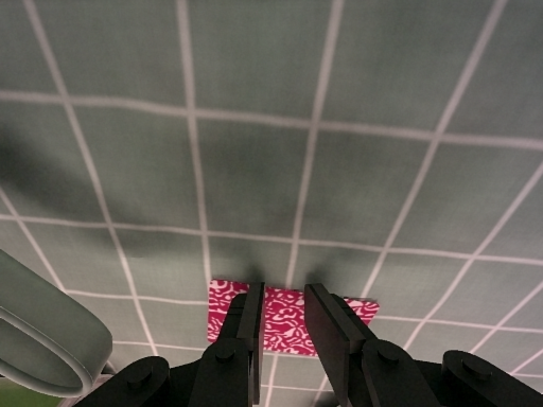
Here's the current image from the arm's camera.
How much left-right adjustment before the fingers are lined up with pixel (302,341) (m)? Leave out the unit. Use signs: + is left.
-0.011

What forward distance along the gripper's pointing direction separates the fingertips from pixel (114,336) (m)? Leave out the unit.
0.033

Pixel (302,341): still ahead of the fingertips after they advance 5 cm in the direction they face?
No.

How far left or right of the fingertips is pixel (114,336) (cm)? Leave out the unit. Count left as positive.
10.6

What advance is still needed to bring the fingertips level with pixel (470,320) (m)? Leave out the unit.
0.016

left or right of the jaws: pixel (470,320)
right

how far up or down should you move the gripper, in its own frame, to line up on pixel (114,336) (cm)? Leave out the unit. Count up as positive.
-4.0

